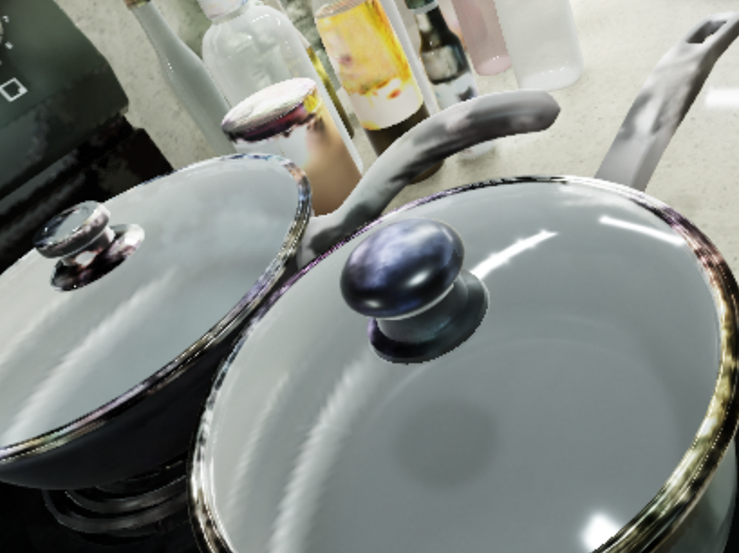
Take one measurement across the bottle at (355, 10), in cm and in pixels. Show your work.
Real size ≈ 5.5 cm
Opposite edges: (318, 27), (378, 0)
Apparent size = √((378 - 318)² + (27 - 0)²) = 66 px
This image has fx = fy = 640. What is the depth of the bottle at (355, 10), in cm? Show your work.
Distance = focal length · real size / apparent size = 640 · 5.5 / 66 = 53.3 cm
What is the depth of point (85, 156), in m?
0.53
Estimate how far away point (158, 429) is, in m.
0.32
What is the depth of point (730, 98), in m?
0.56
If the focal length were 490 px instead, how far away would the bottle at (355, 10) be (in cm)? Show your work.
Distance = focal length · real size / apparent size = 490 · 5.5 / 66 = 40.8 cm
